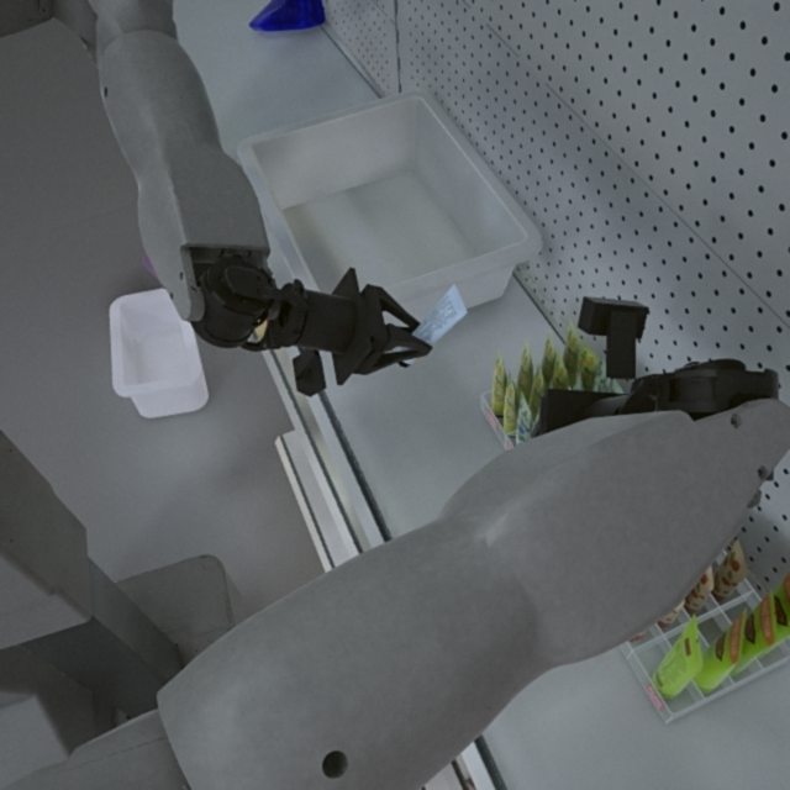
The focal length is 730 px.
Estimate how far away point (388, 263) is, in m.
1.137
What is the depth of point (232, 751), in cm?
28.2
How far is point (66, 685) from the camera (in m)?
1.391
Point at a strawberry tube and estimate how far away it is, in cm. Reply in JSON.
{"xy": [725, 588], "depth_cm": 74.7}
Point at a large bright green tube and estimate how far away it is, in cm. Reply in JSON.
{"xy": [674, 670], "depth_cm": 67.6}
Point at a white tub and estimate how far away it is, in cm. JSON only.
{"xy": [170, 353], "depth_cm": 240.2}
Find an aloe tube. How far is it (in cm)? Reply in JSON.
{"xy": [716, 659], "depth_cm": 66.6}
